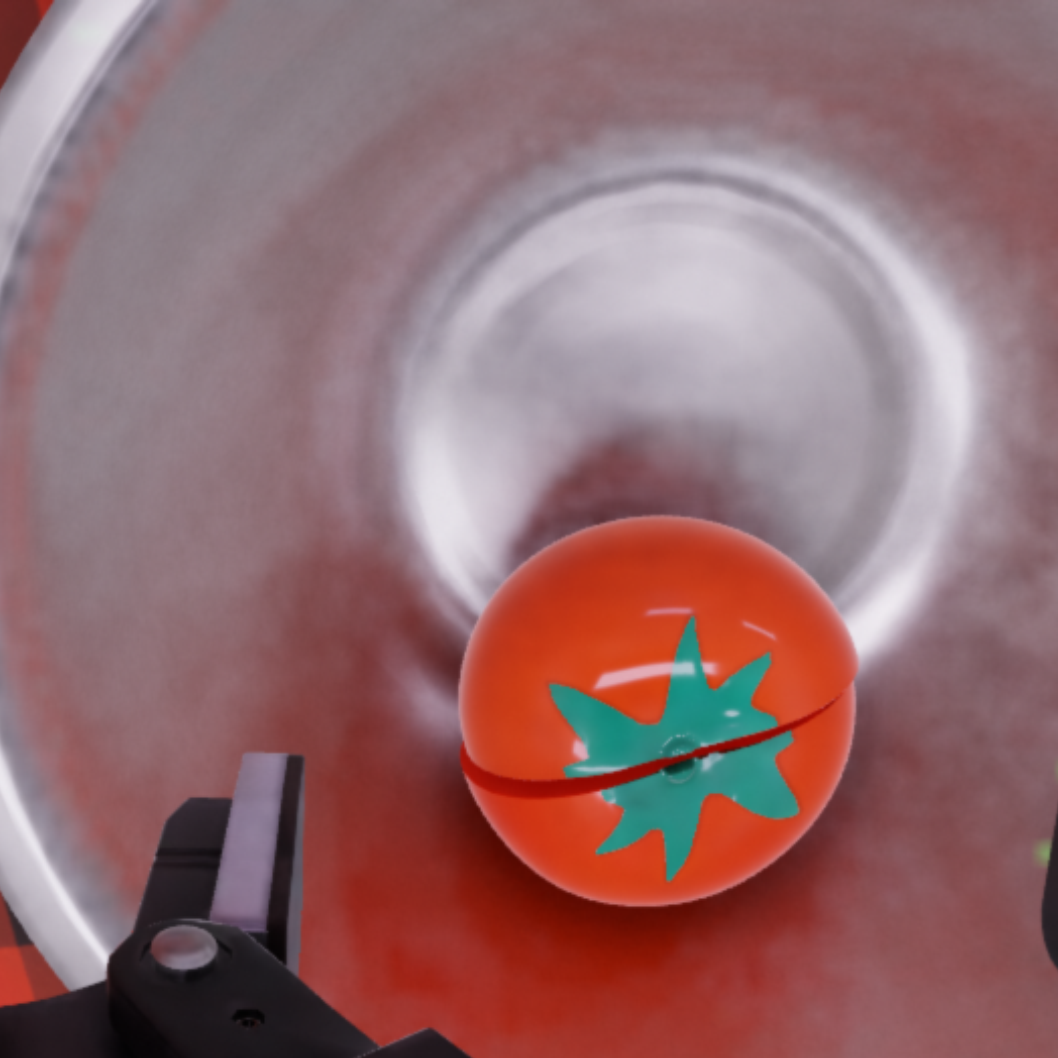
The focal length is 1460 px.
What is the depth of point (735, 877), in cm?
21.3
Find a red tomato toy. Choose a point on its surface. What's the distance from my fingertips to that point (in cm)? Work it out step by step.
Where the fingertips would meet: at (651, 800), depth ~ 16.9 cm
Red tomato toy: at (534, 685), depth ~ 20.4 cm
Forward = object depth - fingertip depth = 20.4 - 16.9 = 3.5 cm
Right of the fingertips ~ -0.9 cm
Down from the fingertips ~ -1.1 cm
Distance = sqrt(forward**2 + right**2 + down**2) = sqrt(3.5**2 + (-0.9)**2 + (-1.1)**2) = 3.8 cm
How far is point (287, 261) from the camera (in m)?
0.21
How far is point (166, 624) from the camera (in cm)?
20.9
